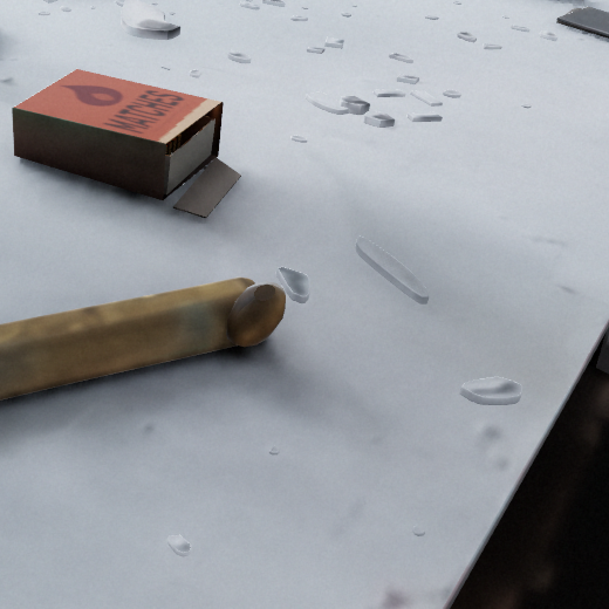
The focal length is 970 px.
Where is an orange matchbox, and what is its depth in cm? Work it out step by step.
Position in the image: (182, 141)
Edges: (24, 100), (225, 164)
Apparent size = sqrt((225 - 24)^2 + (164 - 100)^2) = 211 px
True size: about 6.7 cm
Depth = focal length * true size / apparent size = 970 * 6.7 / 211 = 30.8 cm
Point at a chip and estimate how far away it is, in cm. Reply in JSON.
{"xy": [384, 264], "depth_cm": 26.6}
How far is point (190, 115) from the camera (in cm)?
29.6
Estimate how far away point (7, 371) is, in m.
0.20
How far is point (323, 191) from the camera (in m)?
0.31
